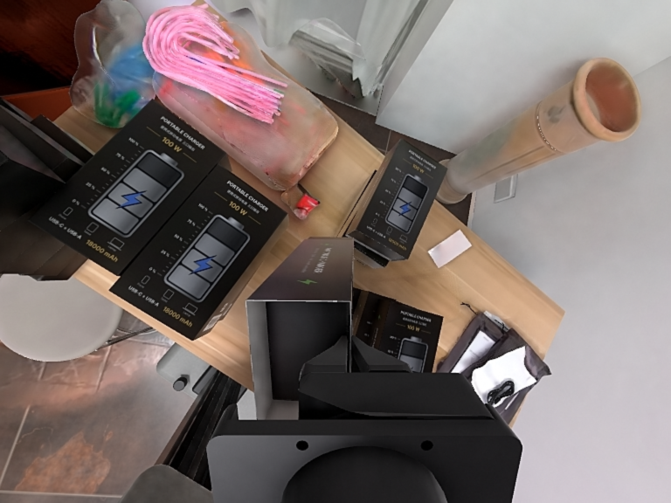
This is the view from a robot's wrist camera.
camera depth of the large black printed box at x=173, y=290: 280 mm.
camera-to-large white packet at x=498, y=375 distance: 596 mm.
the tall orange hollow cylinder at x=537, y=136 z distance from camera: 909 mm.
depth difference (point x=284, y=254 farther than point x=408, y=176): 125 mm.
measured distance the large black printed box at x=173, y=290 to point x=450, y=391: 287 mm.
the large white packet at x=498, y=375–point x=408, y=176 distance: 514 mm.
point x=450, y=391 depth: 98 mm.
